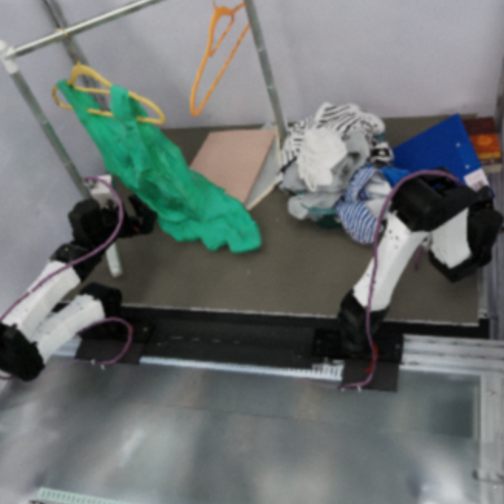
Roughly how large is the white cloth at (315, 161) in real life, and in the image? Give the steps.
Real size ≈ 15.6 cm
Edge pixels: (305, 182), (333, 129)
Size in pixels = √((333 - 305)² + (182 - 129)²) = 60 px
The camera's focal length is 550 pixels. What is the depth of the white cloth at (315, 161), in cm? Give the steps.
Distance = focal length · real size / size in pixels = 550 · 15.6 / 60 = 143.0 cm
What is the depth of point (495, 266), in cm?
133.7
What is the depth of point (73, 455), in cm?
125.5
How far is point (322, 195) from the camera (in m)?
1.39
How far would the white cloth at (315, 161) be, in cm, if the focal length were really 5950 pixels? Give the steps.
Distance = focal length · real size / size in pixels = 5950 · 15.6 / 60 = 1547.0 cm
